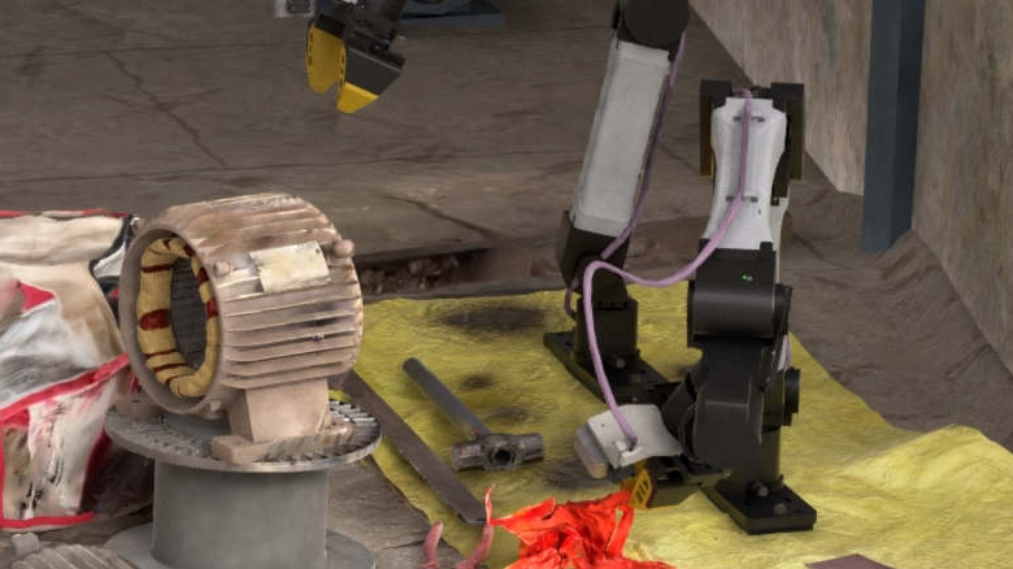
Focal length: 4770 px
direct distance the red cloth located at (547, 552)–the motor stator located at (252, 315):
1.1 ft
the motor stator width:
0.7 ft
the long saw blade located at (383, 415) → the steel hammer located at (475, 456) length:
0.5 ft
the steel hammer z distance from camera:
14.8 ft
